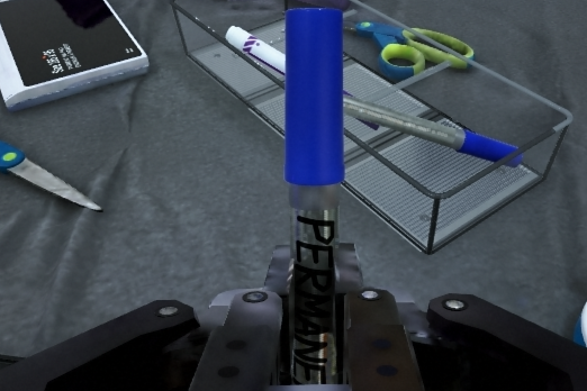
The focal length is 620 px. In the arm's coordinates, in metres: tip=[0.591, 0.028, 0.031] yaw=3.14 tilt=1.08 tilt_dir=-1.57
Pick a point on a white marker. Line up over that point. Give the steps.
White marker: pixel (250, 45)
Where the gripper would land: (317, 355)
Gap right in the picture ≈ -0.055 m
Gap up in the picture ≈ 0.304 m
Picture right, in the arm's axes = (cos(yaw), sin(yaw)) = (cos(3.14), sin(3.14)) = (-1.000, 0.002)
Picture up, in the arm's axes = (-sin(yaw), cos(yaw)) = (-0.002, -1.000)
Move = gap right · picture right + gap up · picture up = -0.055 · (-1.000, 0.002) + 0.304 · (-0.002, -1.000) = (0.054, -0.304) m
Target = tip + move = (0.591, 0.028) + (0.054, -0.304) = (0.645, -0.276) m
Length of the move = √(0.054² + (-0.304)²) = 0.309 m
Lined up to begin with (within 0.02 m)? 0.309 ≥ 0.02, so no
